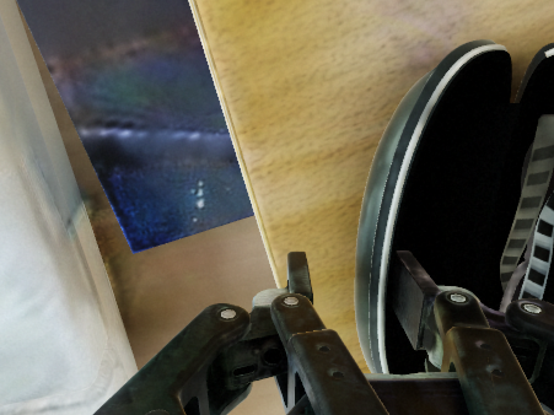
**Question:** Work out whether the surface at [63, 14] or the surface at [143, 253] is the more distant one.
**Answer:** the surface at [143, 253]

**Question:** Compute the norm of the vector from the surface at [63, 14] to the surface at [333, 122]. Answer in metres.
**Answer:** about 0.586 metres

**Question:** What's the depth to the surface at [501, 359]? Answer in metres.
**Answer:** about 0.088 metres

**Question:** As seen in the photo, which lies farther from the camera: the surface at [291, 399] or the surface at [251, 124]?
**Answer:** the surface at [251, 124]

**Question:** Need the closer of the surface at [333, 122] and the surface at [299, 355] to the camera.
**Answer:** the surface at [299, 355]

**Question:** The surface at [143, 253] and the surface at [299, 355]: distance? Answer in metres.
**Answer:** about 1.124 metres

